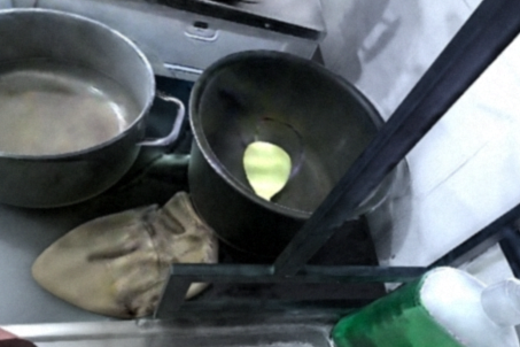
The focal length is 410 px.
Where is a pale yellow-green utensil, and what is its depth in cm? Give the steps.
Location: (270, 178)
Opposite edges: (243, 158), (286, 180)
Apparent size = sqrt((286 - 243)^2 + (180 - 158)^2) = 48 px
Real size: about 6.8 cm
Distance from the camera = focal length * real size / apparent size = 410 * 6.8 / 48 = 58.1 cm
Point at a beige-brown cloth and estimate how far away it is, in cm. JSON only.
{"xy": [125, 259], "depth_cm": 43.2}
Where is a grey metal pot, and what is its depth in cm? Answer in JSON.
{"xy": [79, 78], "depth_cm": 51.5}
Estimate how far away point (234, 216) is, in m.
0.423
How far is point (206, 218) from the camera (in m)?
0.468
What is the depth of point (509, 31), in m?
0.171
